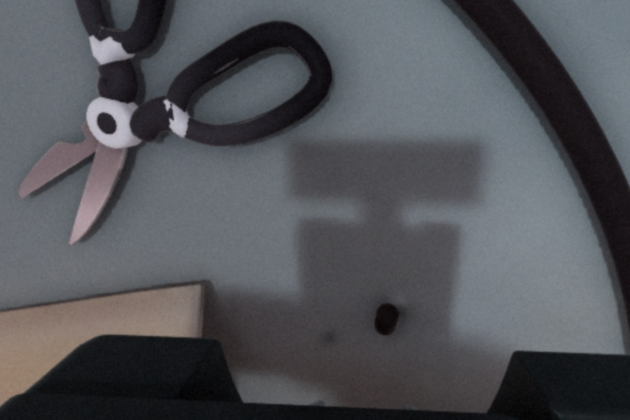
the long black rubber cord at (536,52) position wrt fingertips:
right 2.6 in, then up 5.5 in, then forward 1.7 in
the surface at (575,126) depth from viewpoint:
5.5 in
fingertips → the surface at (598,202):
5.4 in
left/right shift for the surface at (575,126):
right 3.4 in
Aim at the surface at (575,126) image vertical direction:
up
